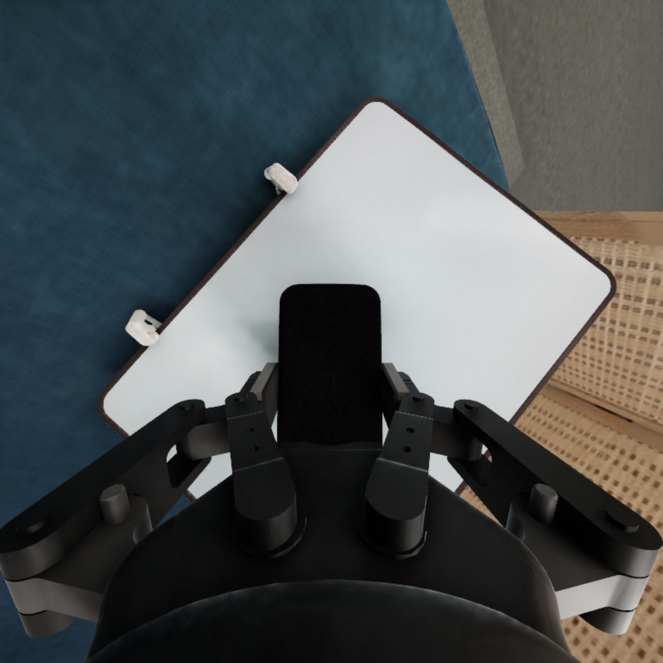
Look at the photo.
What distance is the surface at (x=512, y=337) from the camera at? Report lengths in cm. No need to be exact.
=> about 19 cm
Which is the far one, the surface at (x=175, y=84) or the surface at (x=330, y=337)?
=> the surface at (x=175, y=84)
Distance from camera to the surface at (x=57, y=134): does it exceed 40 cm?
=> no
Tell me if the surface at (x=326, y=118) is nearer to the camera than 40 cm.
=> yes
